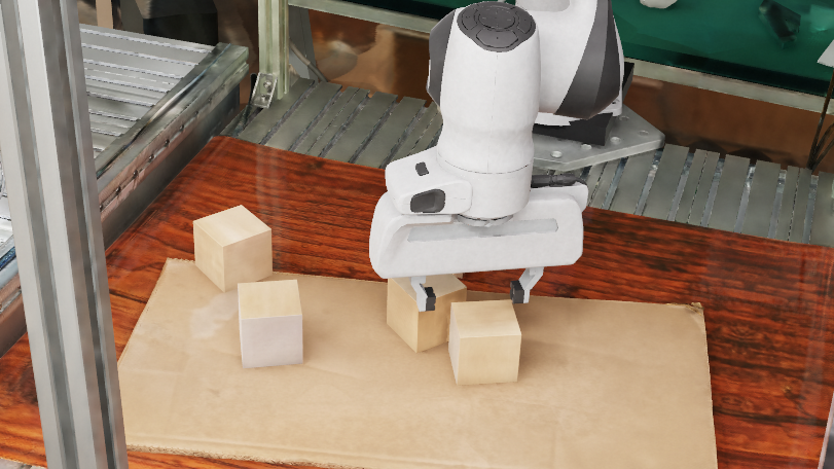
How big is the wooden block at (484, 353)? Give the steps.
True size ≈ 8.0 cm
Edges: (482, 301), (486, 383)
Apparent size = √((486 − 482)² + (383 − 301)²) = 82 px
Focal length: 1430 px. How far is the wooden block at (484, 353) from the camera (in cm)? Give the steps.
Depth = focal length × true size / apparent size = 1430 × 8.0 / 82 = 139.5 cm
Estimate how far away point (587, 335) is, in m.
1.474
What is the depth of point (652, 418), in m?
1.364
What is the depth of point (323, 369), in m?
1.397
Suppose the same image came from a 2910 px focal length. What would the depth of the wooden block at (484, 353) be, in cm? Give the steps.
Depth = focal length × true size / apparent size = 2910 × 8.0 / 82 = 283.9 cm
